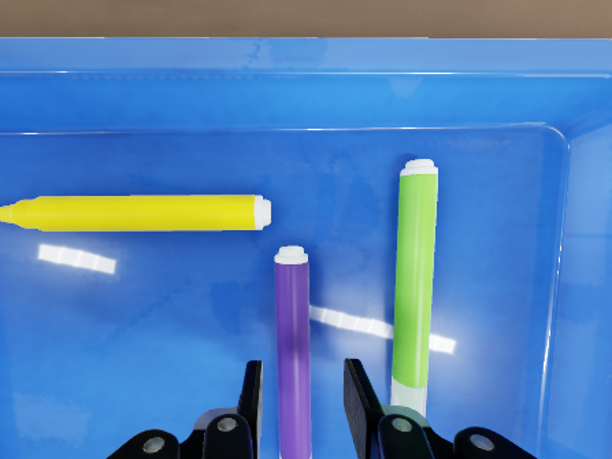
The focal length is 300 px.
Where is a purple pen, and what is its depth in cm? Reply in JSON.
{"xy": [290, 262], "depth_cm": 12.7}
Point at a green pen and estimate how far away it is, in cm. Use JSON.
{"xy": [421, 241], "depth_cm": 12.7}
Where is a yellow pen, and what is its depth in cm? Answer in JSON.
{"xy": [244, 218], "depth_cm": 12.5}
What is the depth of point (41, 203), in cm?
12.5
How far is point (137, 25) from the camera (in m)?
0.133
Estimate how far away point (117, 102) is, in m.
0.121
